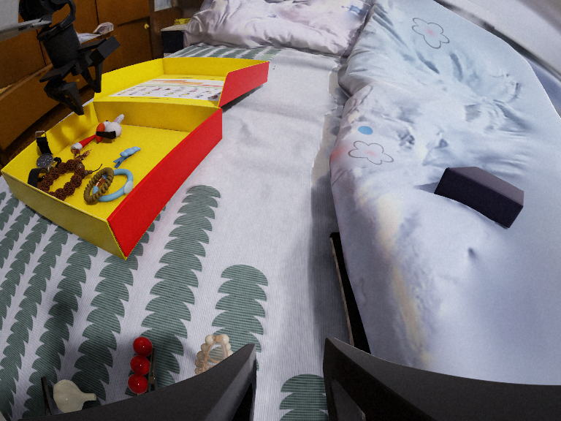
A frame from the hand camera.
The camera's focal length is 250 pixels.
Give an estimate of the distance between the garlic hair clip seen at x=69, y=395 and the dark purple block seen at x=503, y=195. [m] Format: JSON
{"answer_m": 0.461}
Which one's nearer, the brown beaded bracelet seen at x=79, y=167 or the dark purple block seen at x=503, y=195? Format: JSON
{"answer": "dark purple block"}
Which is the closer of the two, the surface at x=357, y=233 or the brown coil hair tie seen at x=87, y=195? Format: JSON
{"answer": "surface at x=357, y=233"}
Compared with the light blue bangle seen at x=114, y=195, is the garlic hair clip seen at x=69, y=395 farther from the camera? Format: JSON
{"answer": false}
From where the camera sits, does the red candied fruit hair clip seen at x=139, y=367 lie nearer than the white rabbit hair clip seen at x=115, y=131? Format: JSON
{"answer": true}
Camera-to-surface at x=309, y=33 range? [m] Format: JSON
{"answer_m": 0.789}
Can you tell if the black strap wristwatch seen at x=49, y=161 is closer to the camera than the surface at x=484, y=390? Format: JSON
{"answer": false}
What is the distance between the camera and the surface at x=95, y=210? [m] Format: JSON
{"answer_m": 0.269}
